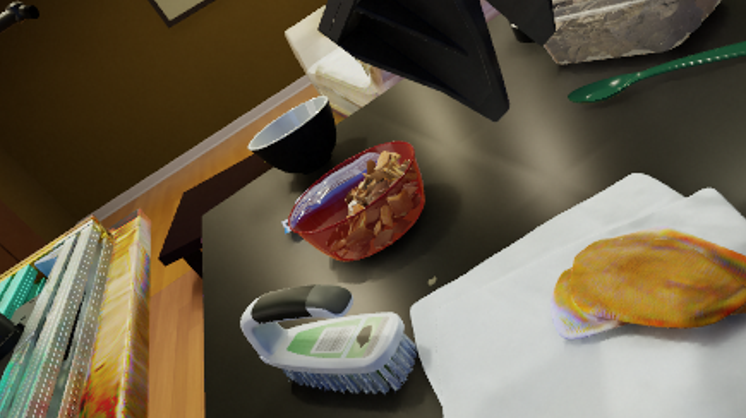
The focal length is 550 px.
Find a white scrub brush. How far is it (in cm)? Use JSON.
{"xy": [342, 352], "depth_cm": 30.3}
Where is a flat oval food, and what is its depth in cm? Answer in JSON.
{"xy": [607, 274], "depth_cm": 27.2}
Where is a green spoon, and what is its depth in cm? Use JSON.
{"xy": [580, 95], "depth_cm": 47.0}
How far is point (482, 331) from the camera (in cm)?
29.8
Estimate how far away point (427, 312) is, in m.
0.335
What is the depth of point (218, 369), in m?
0.410
